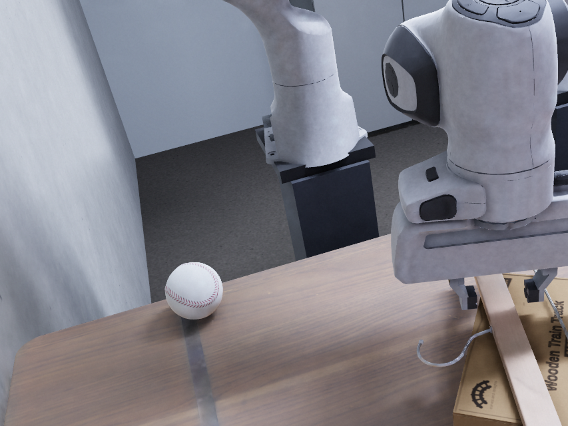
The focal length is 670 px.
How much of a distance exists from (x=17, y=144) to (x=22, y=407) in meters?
0.57

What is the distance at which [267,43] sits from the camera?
1.06 meters

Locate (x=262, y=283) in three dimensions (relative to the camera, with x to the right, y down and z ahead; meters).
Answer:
(-0.029, 0.094, 0.896)

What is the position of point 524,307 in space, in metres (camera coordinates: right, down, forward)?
(0.241, 0.095, 0.664)

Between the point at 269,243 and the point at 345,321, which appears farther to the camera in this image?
the point at 269,243

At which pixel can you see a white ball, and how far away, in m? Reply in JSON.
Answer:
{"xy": [197, 294], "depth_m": 0.810}

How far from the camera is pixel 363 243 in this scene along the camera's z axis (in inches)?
36.65

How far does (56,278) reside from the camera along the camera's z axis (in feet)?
3.88

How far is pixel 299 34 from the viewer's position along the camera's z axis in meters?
1.02

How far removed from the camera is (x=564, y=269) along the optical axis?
0.81 m

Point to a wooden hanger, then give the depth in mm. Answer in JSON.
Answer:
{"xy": [528, 373], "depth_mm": 575}

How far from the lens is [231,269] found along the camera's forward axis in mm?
2481

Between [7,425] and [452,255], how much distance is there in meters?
0.53

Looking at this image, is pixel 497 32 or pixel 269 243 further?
pixel 269 243

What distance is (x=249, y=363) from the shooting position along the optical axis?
76.8cm

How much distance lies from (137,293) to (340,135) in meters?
1.21

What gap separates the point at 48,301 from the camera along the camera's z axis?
42.88 inches

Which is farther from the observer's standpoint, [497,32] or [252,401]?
[252,401]
